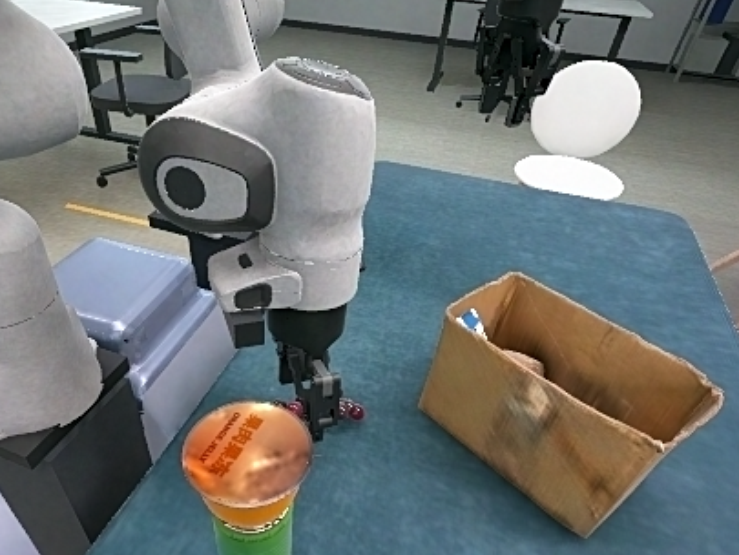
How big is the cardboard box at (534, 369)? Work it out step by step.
Real size ≈ 23.9 cm
Edge pixels: (453, 303), (654, 467)
Apparent size = √((654 − 453)² + (467 − 303)²) = 259 px
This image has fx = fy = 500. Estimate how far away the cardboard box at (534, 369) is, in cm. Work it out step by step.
Distance from the camera = focal length × real size / apparent size = 500 × 23.9 / 259 = 46.1 cm
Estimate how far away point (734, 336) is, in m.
0.78
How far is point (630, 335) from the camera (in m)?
0.53
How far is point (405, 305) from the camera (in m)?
0.80
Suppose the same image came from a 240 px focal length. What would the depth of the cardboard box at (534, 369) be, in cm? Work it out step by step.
Distance from the camera = focal length × real size / apparent size = 240 × 23.9 / 259 = 22.1 cm
